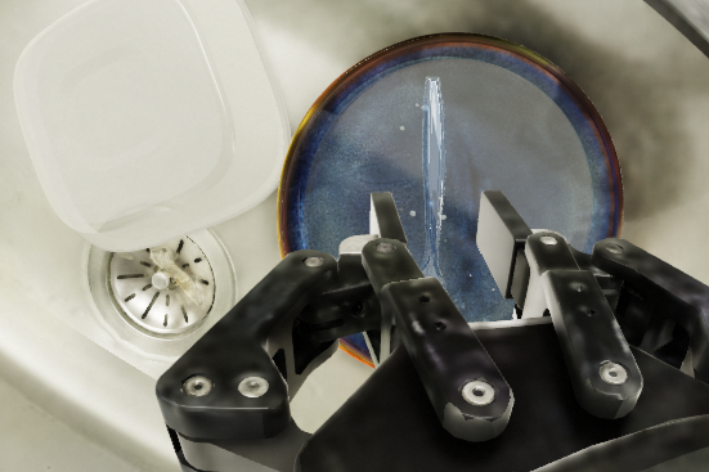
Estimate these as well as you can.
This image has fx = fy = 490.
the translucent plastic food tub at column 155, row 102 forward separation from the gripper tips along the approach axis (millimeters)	101
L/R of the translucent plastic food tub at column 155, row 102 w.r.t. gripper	left
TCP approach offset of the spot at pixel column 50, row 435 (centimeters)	3.9
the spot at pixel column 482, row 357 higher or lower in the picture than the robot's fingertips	lower
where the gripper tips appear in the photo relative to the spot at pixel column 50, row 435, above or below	above
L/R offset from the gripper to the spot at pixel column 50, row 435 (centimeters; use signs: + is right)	-23.2
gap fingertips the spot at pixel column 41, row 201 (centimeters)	29.3
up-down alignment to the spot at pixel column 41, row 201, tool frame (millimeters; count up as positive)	-58
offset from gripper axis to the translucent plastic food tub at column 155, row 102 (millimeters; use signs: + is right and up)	-134, 20
